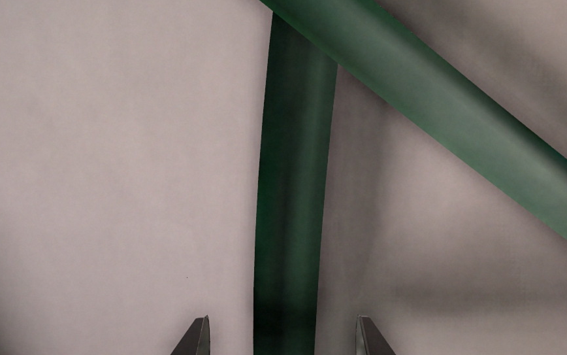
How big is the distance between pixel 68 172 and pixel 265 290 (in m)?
0.028

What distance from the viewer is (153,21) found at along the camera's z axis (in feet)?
0.294

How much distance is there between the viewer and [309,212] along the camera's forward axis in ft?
0.307

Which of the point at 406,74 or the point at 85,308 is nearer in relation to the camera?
the point at 406,74

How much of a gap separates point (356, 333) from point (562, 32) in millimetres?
44

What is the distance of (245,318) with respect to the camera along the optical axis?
0.357 feet

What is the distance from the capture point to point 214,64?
3.62 inches

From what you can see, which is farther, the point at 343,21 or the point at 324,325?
the point at 324,325

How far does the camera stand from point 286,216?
0.095 m

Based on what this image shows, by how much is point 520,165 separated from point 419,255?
0.020 meters

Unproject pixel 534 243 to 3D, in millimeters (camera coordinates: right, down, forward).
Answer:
(32, 8, 103)

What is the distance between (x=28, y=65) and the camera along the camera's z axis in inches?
3.63

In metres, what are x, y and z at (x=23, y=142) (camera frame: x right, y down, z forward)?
(-0.031, -0.004, 0.097)

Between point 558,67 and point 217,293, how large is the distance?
51mm

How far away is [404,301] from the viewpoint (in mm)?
107

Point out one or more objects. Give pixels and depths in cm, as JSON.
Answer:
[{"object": "green strip", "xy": [281, 260], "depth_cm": 9.7}]

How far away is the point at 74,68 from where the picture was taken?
0.092 meters
